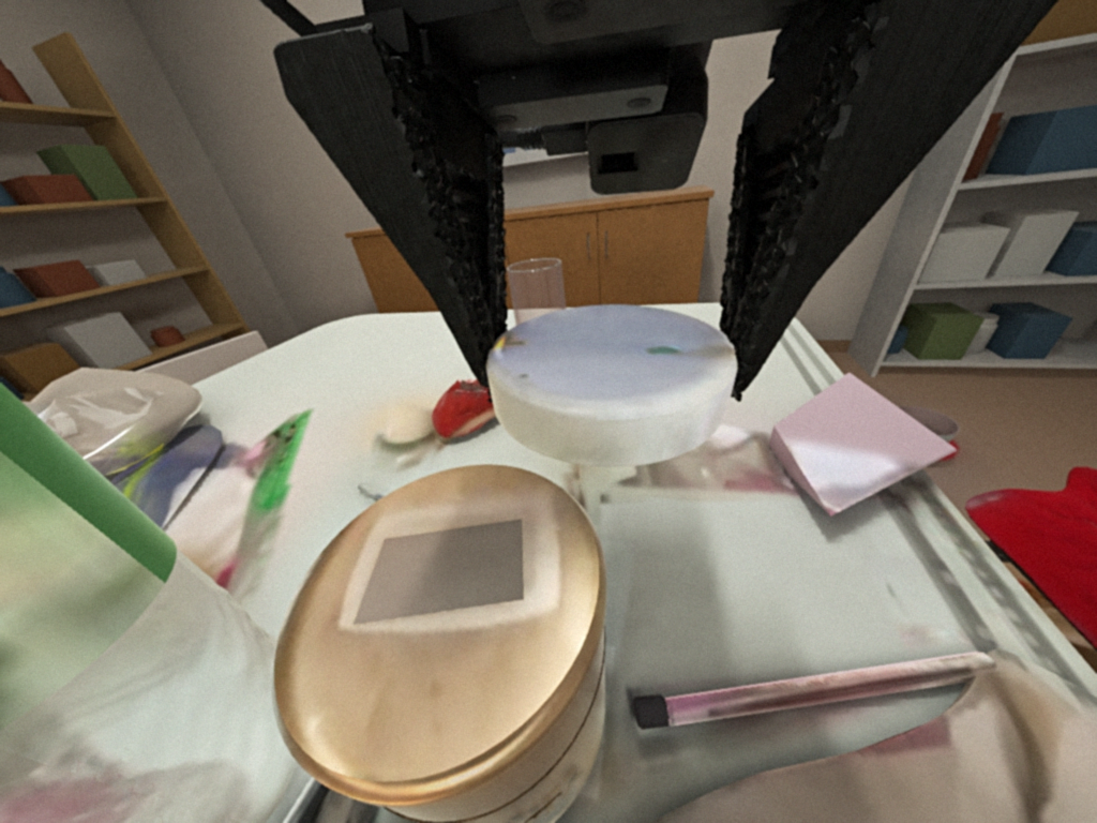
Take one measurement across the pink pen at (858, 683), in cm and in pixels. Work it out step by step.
True span: about 12.6 cm
Edge pixels: (668, 711), (996, 663)
Span in pixels = sqrt((996 - 668)^2 + (711 - 663)^2) = 331 px
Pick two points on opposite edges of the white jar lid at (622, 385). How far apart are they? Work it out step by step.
True span: about 5.7 cm
Edge pixels: (489, 385), (732, 385)
Span in pixels = 732 - 489 = 243 px
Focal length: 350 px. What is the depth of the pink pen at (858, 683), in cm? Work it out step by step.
Depth = focal length * true span / span in pixels = 350 * 12.6 / 331 = 13.3 cm
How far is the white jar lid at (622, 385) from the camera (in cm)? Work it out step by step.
Depth = focal length * true span / span in pixels = 350 * 5.7 / 243 = 8.2 cm
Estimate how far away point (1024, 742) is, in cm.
11.6
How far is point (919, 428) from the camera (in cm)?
23.1
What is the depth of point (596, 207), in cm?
150.7
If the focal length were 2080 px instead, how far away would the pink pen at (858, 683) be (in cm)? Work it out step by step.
Depth = focal length * true span / span in pixels = 2080 * 12.6 / 331 = 79.2 cm
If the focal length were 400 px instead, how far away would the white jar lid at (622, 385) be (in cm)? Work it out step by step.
Depth = focal length * true span / span in pixels = 400 * 5.7 / 243 = 9.4 cm
